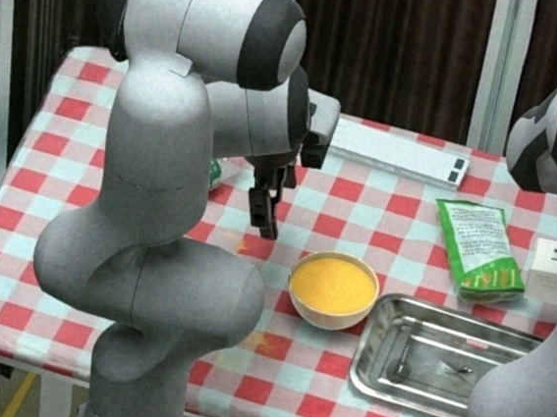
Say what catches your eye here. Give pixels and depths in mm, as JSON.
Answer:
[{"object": "green snack bag", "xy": [466, 235], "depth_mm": 3155}, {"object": "long flat white bar", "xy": [349, 148], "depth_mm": 3288}]

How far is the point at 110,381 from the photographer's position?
2.657 meters

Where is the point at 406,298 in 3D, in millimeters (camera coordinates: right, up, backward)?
(164, -116, -3084)

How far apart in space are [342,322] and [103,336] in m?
0.429

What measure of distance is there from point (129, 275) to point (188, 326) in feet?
0.272

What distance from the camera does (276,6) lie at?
238.5 cm

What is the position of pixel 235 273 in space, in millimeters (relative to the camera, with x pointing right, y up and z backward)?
(-46, -69, -2561)

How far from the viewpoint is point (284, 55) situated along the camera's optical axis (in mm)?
2386

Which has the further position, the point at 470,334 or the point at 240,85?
the point at 470,334

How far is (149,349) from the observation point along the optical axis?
8.565 ft

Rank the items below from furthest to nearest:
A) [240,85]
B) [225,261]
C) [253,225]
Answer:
1. [253,225]
2. [225,261]
3. [240,85]

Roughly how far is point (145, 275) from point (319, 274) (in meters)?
0.548

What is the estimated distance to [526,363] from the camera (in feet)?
8.132

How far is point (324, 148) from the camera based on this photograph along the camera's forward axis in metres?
2.922

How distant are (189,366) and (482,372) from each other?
0.526 m

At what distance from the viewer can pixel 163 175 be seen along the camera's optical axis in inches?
95.17

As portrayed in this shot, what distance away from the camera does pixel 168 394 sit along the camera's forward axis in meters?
2.671

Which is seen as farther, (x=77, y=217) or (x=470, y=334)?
(x=470, y=334)
